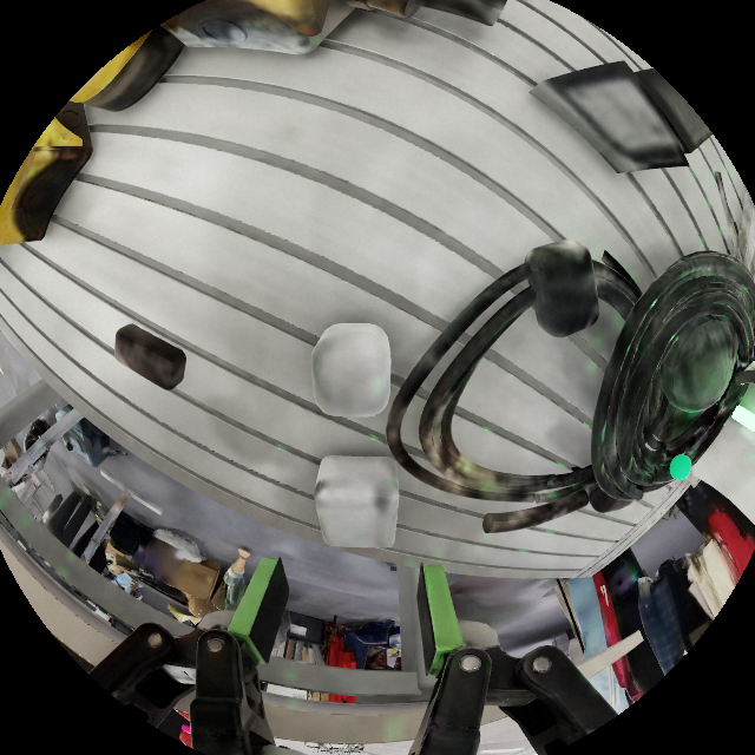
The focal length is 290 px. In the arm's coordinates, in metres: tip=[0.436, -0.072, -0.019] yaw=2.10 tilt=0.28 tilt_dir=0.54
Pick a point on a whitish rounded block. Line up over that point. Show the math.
Whitish rounded block: pixel (343, 500)
Going straight down, the gripper lands at: (355, 520)
Error right in the picture ≈ -0.004 m
Error up in the picture ≈ 0.014 m
Picture right, in the arm's axes = (cos(yaw), sin(yaw)) = (cos(2.10), sin(2.10)) = (-0.505, 0.863)
Picture up, in the arm's axes = (-sin(yaw), cos(yaw)) = (-0.863, -0.505)
Move = error right · picture right + error up · picture up = -0.004 · (-0.505, 0.863) + 0.014 · (-0.863, -0.505) = (-0.010, -0.011) m
New position = tip + move = (0.436, -0.072) + (-0.010, -0.011) = (0.426, -0.083) m
Length of the move = √((-0.010)² + (-0.011)²) = 0.015 m
Lined up before moving (within 0.02 m)? 0.015 < 0.02, so yes
